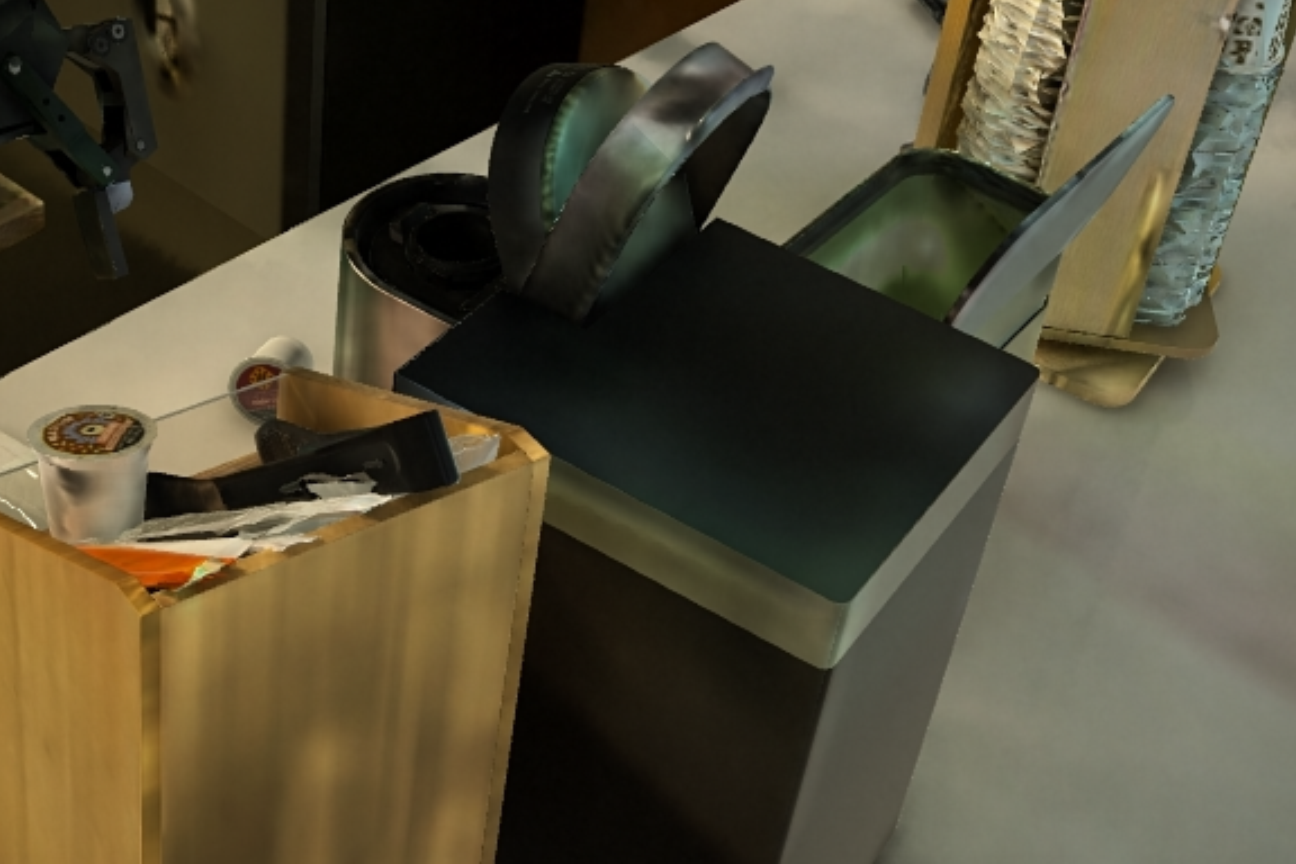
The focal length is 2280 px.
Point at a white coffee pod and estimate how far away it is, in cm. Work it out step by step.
Location: (113, 442)
Edge pixels: (41, 473), (145, 473)
Span in the image = 145 − 41 = 104 px
Physical span ≈ 4.0 cm
Distance from the camera = focal length × physical span / span in the image = 2280 × 4.0 / 104 = 87.7 cm
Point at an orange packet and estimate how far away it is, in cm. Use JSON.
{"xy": [208, 563], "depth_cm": 76.6}
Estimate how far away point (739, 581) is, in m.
0.937
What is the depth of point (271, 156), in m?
2.888
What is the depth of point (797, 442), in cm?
98.9
